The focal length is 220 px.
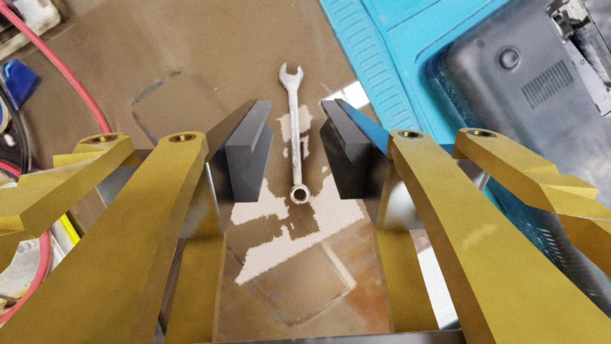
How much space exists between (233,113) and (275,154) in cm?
7.4

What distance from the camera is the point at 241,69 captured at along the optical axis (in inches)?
6.26

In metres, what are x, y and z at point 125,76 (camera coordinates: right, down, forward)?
(-0.126, -0.067, 0.156)

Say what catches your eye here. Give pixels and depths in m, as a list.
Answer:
- silver wrench [290, 79]: 0.157 m

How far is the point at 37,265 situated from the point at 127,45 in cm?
16.4

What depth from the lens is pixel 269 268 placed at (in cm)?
17.5

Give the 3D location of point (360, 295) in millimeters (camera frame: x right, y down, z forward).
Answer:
(44, 101, 181)

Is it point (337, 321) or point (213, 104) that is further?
point (337, 321)

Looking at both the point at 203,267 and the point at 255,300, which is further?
the point at 255,300

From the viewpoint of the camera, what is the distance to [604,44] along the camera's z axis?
13.8 centimetres

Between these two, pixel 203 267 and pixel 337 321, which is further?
pixel 337 321

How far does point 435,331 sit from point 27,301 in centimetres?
3.5

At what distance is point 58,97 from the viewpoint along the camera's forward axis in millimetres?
155

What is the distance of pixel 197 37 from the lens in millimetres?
155

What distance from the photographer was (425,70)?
0.16 m

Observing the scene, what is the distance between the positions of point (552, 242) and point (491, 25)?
0.492ft

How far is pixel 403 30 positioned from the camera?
0.16 metres

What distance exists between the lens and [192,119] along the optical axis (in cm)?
16.1
